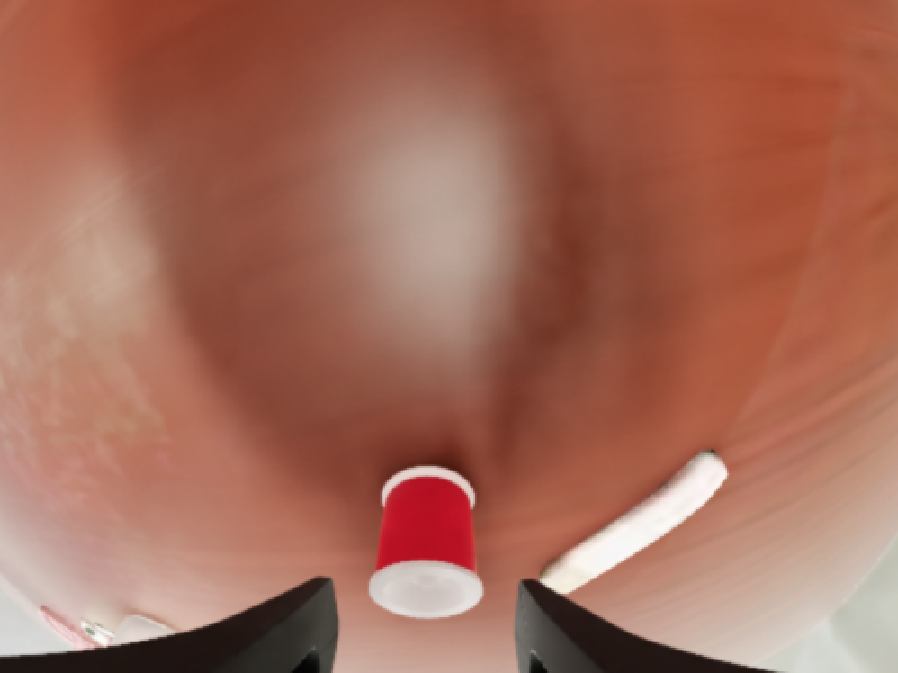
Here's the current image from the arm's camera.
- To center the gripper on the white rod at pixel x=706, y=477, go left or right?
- Should be right.
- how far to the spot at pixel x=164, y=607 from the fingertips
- 7.0 in, roughly.
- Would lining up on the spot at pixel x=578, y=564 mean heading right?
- Yes.
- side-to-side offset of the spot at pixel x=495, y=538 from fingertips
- That's 0.7 in right.
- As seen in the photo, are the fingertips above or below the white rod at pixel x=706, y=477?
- In the photo, the fingertips are below the white rod at pixel x=706, y=477.
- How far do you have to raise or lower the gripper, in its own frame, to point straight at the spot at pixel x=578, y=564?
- It's 0.7 in down.
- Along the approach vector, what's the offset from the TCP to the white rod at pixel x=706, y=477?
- 0.9 in in the pointing direction.
